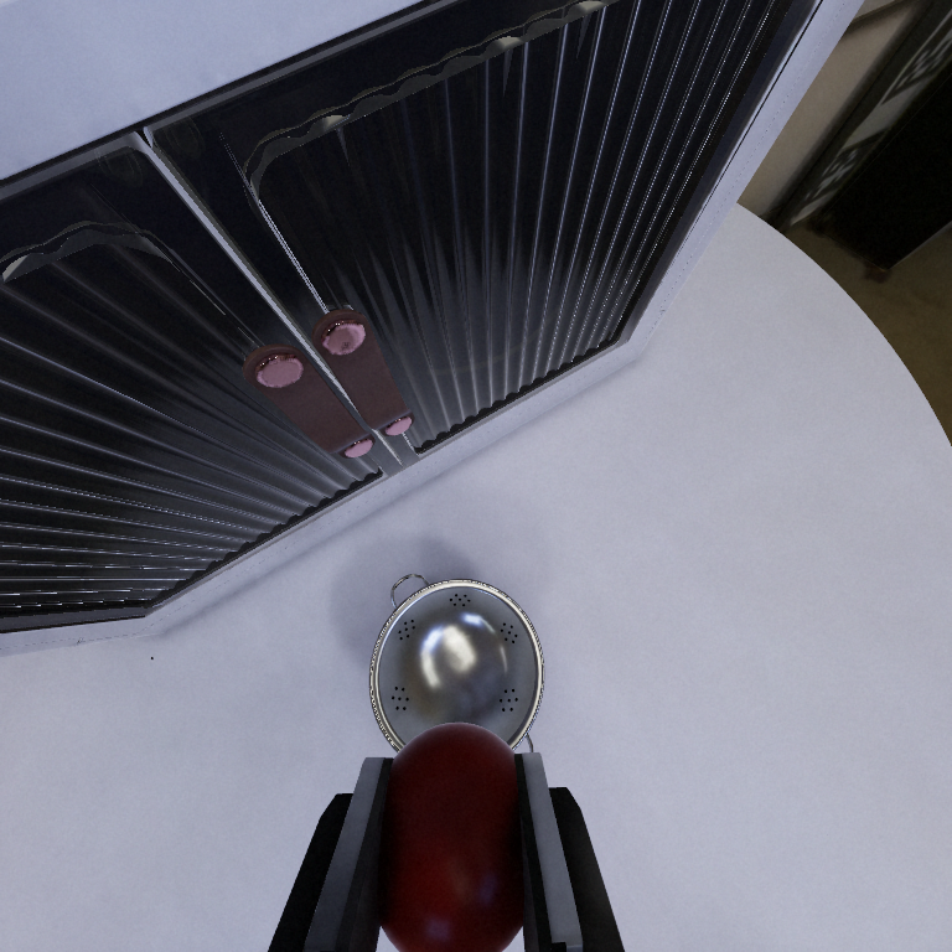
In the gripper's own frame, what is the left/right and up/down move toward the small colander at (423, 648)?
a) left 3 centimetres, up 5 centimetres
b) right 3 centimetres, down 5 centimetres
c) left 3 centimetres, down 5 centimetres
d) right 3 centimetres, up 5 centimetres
c)
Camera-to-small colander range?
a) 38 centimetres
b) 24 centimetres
b)
